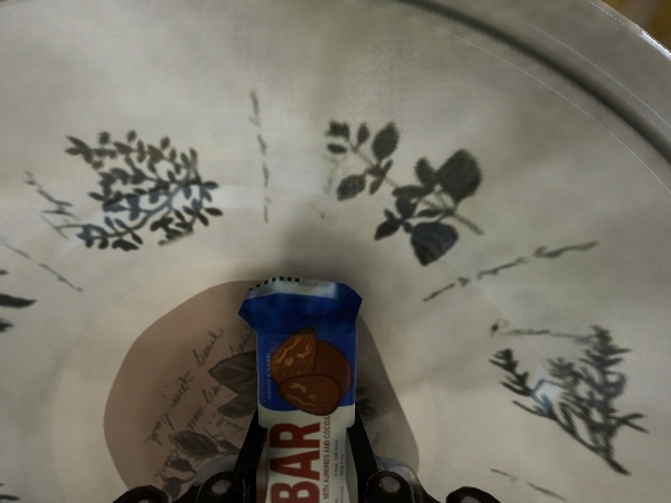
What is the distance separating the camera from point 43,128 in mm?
67

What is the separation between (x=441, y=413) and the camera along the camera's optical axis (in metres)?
0.13

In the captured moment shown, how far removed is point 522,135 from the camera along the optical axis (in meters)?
0.07

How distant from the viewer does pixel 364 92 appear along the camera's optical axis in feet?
0.23

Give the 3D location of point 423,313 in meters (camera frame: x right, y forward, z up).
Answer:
(0.035, 0.118, -0.026)

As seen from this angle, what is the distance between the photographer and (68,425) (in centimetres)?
11.2

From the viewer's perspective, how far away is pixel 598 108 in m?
0.06

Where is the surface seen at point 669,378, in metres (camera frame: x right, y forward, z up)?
(0.095, 0.089, -0.037)

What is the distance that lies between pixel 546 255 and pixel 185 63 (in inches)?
4.61

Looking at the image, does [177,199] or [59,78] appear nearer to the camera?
[59,78]

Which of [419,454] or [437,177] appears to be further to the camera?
[419,454]

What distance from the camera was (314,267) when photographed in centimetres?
11.3

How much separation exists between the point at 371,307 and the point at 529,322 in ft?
0.18

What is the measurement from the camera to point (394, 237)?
4.15 inches

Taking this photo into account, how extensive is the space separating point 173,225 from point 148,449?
0.360 ft

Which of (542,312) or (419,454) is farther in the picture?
(419,454)

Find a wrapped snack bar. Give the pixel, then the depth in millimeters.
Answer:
(304,347), 92 millimeters

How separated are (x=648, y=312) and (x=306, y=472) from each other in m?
0.12
